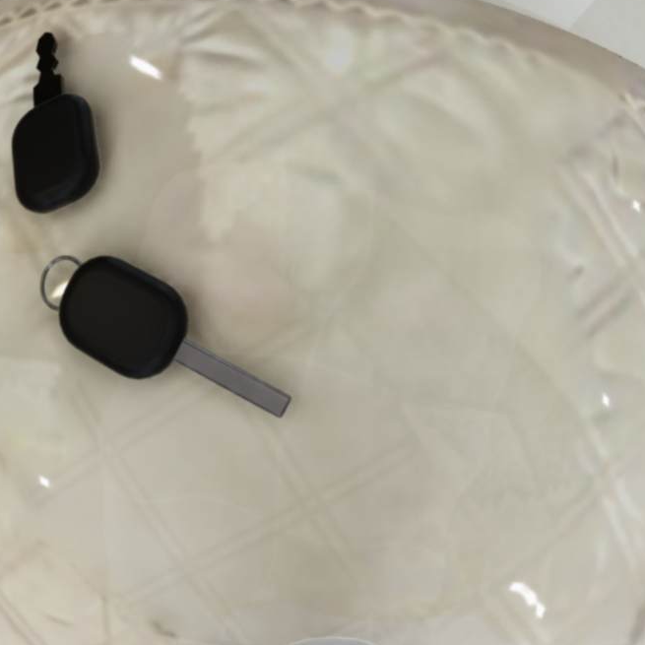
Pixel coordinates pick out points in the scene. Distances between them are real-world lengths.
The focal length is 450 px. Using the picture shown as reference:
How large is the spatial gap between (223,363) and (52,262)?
56 mm

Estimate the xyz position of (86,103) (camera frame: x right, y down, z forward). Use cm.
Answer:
(-6.5, -6.5, 10.7)

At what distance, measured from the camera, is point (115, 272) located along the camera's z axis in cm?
10.3

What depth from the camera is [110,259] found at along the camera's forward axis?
0.104m

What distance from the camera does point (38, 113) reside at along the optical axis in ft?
0.342

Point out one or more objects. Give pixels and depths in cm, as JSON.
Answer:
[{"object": "black car key", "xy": [62, 175], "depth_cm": 10.4}, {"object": "black key fob", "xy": [97, 303], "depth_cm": 10.2}]

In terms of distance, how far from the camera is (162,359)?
0.337 ft

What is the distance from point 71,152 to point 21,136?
2.1cm

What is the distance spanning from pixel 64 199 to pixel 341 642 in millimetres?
127

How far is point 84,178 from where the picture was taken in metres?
0.105

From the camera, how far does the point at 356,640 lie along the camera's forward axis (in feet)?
0.249

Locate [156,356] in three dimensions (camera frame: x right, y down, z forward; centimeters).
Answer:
(-3.9, 0.7, 10.2)

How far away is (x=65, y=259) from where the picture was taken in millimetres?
108

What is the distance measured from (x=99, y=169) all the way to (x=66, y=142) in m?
0.013

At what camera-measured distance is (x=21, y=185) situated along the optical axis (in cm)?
10.3
